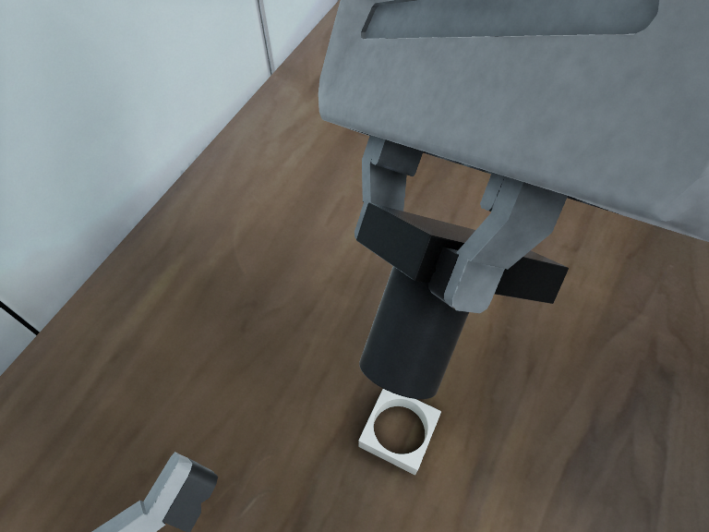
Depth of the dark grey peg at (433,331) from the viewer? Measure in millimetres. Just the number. 197
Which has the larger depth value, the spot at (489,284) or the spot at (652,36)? spot at (489,284)
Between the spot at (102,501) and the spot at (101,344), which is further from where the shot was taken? spot at (101,344)
